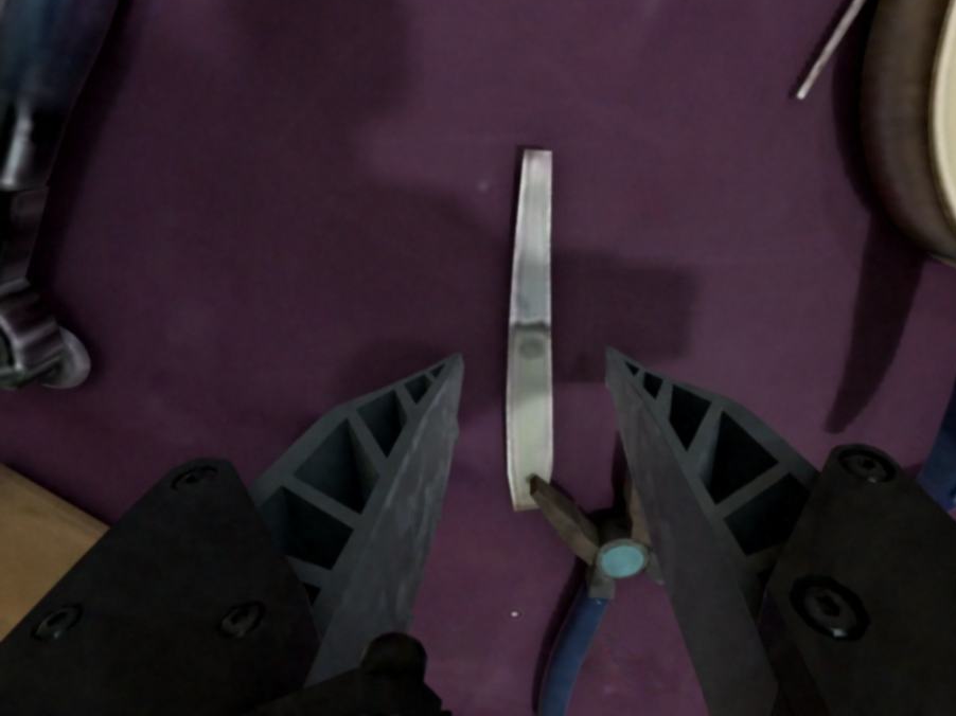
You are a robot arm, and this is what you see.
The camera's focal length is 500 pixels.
The distance separating the thin rod @ (828, 51) from the fingertips is 10 centimeters.
The distance separating the spot at pixel (34, 250) from the fingertips is 13 centimeters.
The distance separating the spot at pixel (548, 226) from the fingertips is 4 centimeters.
The distance separating the spot at pixel (64, 336) from the fingertips is 12 centimeters.
